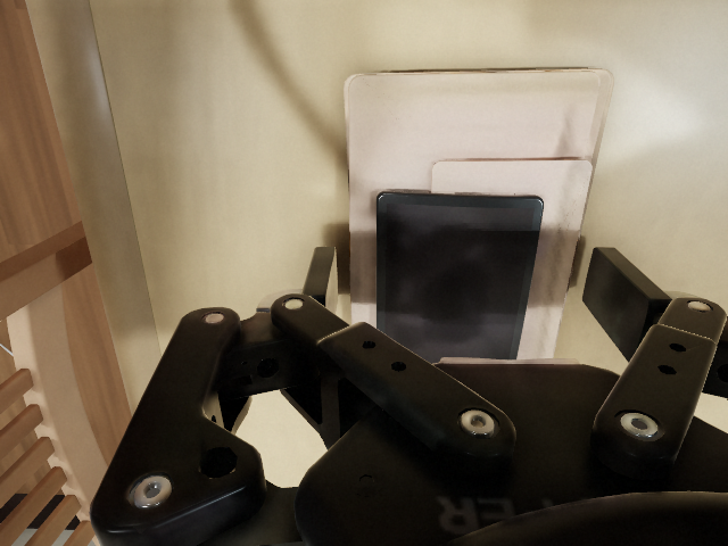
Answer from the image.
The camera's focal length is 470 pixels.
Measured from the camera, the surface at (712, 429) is 83 millimeters away.
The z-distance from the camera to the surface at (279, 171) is 154 millimeters.
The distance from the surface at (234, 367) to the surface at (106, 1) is 111 millimeters.
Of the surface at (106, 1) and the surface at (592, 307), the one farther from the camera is the surface at (592, 307).
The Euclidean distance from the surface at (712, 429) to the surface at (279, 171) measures 130 millimeters.
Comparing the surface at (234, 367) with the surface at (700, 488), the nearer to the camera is the surface at (700, 488).
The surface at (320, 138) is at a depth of 149 millimeters.
